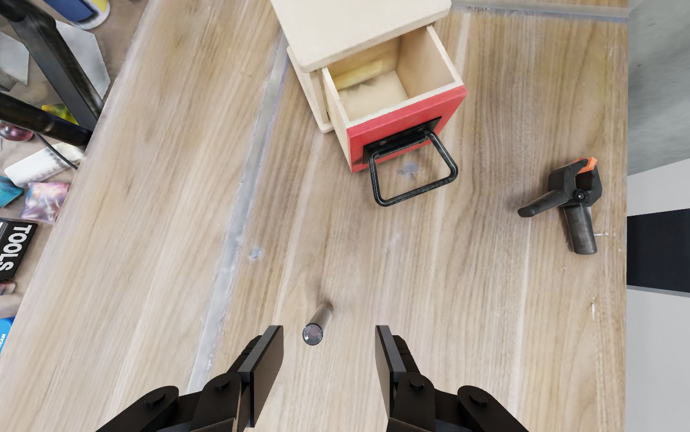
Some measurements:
**Which lies at the greater depth: the white block at 27,166 or the light wooden box at 384,87?
A) the light wooden box B) the white block**
B

**What's the camera depth reading for the spot at pixel 513,156?
A) 13.2 centimetres B) 27.6 centimetres**
B

**what depth is the black spring clamp at 571,183 at
A) 24.0 centimetres B) 35.4 centimetres**
A

**Along the viewing direction, how far away is the spot at pixel 295,102?
A) 51.1 centimetres B) 30.9 centimetres**
B

**Estimate depth: the spot at pixel 377,186.
A) 45.2 centimetres B) 89.8 centimetres C) 22.8 centimetres**
C

**camera to the spot at pixel 382,200 distance pls
A) 23.0 centimetres B) 44.7 centimetres**
A

**Which is closer: the spot at pixel 302,67, the spot at pixel 266,181?
A) the spot at pixel 266,181 B) the spot at pixel 302,67**
B

**What depth would a depth sensor at the camera report for the spot at pixel 10,252?
A) 24.3 centimetres B) 67.1 centimetres C) 40.4 centimetres D) 111.6 centimetres**
C

